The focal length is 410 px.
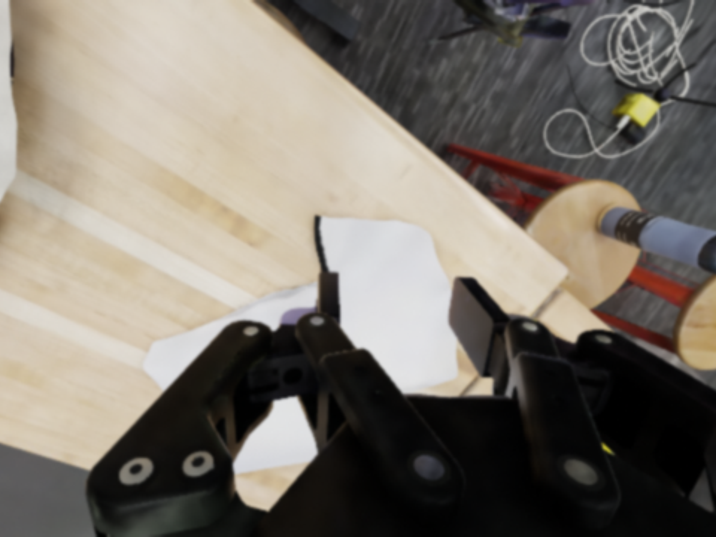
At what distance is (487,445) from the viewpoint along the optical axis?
0.270ft

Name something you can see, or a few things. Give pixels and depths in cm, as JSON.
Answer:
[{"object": "stool", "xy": [703, 339], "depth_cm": 121.4}, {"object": "blue flask", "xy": [625, 220], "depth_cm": 91.3}]

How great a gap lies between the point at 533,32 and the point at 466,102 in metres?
1.052

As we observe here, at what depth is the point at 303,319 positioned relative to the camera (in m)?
0.116

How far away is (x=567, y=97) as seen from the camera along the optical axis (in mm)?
1584

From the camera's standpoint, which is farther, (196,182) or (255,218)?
(255,218)

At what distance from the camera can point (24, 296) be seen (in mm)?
423

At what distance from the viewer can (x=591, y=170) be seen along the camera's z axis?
1.728m

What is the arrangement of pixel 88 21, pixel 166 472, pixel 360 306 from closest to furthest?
pixel 166 472 < pixel 88 21 < pixel 360 306

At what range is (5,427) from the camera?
18.65 inches

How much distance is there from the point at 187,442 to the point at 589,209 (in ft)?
3.426

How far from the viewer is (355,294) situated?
0.521 meters

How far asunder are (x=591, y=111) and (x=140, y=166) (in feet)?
5.645

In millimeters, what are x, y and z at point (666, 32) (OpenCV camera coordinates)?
(1116, -864, 1584)

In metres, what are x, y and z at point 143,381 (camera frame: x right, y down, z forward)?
(-0.272, 0.142, 0.498)

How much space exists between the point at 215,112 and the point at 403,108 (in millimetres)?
1155

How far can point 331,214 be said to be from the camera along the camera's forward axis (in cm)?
47.8

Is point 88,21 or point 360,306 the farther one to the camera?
point 360,306
